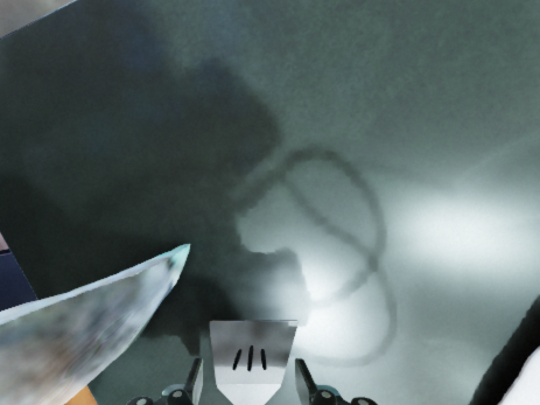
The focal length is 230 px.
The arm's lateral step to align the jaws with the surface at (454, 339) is 17 cm right.
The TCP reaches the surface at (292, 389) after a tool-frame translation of 4 cm right, 3 cm down and 1 cm forward.
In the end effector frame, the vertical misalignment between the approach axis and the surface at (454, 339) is 2 cm up.
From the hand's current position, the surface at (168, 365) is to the left.
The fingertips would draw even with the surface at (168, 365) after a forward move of 1 cm.
